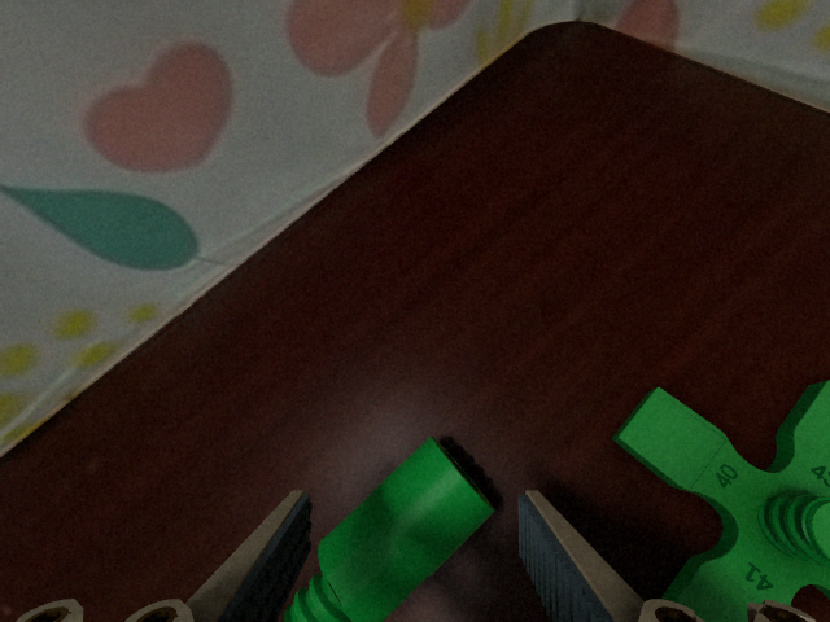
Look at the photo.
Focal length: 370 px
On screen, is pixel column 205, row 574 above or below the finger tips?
In the photo, pixel column 205, row 574 is below the finger tips.
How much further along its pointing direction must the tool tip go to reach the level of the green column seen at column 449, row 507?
0.018 m along the approach axis.
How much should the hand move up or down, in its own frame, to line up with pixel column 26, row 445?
You'd move 0.011 m down.
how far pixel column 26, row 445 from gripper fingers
Something like 0.280 m.
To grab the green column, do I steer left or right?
My answer: right.
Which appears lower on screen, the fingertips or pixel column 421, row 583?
Pixel column 421, row 583 is lower in the photo.
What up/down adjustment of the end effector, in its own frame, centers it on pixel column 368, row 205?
0.155 m up in the tool frame.
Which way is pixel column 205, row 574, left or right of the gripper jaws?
Left, judging by the image.
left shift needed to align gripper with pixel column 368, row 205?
Yes
